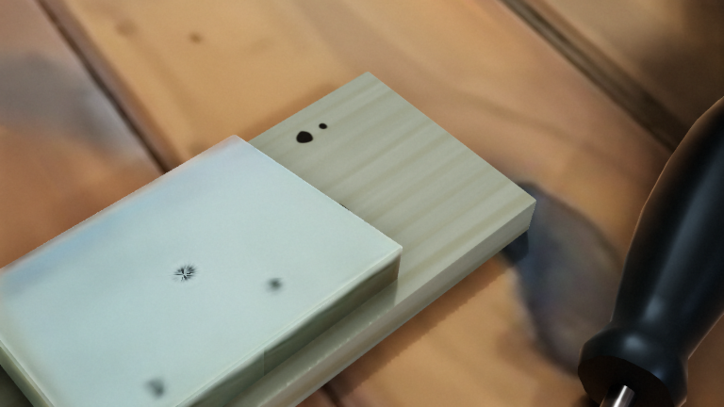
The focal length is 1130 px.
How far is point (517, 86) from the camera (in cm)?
30.7
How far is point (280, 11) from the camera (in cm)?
32.0
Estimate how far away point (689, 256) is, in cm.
23.8
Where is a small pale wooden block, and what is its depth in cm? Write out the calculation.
Pixel: (196, 313)
Edges: (20, 389), (340, 205)
Span in pixels = √((340 − 20)² + (389 − 205)²) = 369 px
True span ≈ 7.6 cm
Depth = focal length × true span / span in pixels = 1130 × 7.6 / 369 = 23.3 cm
